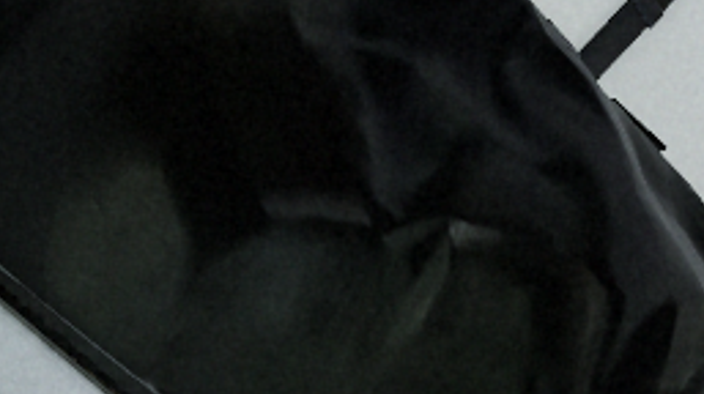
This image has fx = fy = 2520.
Input: Would you say the spot at pixel (x=661, y=47) sits under 300 cm away from the camera?
Output: Yes
Input: Measure the spot at pixel (x=623, y=244) to the spot at pixel (x=165, y=149), straight line.
Output: 21.6 cm
Input: Is the gap between the camera and the spot at pixel (x=478, y=86) smaller than 300 cm?
Output: Yes
Input: Guess how far the spot at pixel (x=373, y=225) is from the lens.
Output: 98.4 cm
Input: Could you tell me how far apart the spot at pixel (x=193, y=58) and the spot at pixel (x=661, y=47) really are?
Output: 57.3 cm
Input: Measure the straight-line distance from the spot at pixel (x=469, y=47) to the spot at pixel (x=373, y=225).
Output: 9.9 cm
